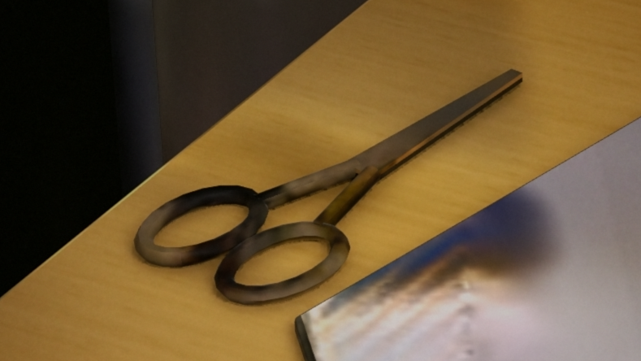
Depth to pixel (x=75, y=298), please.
Its depth is about 113.4cm.
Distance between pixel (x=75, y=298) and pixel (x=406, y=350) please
The distance is about 13.7cm.
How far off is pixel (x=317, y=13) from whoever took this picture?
Looks like 151.2cm.
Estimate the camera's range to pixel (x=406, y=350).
Its depth is about 108.3cm.
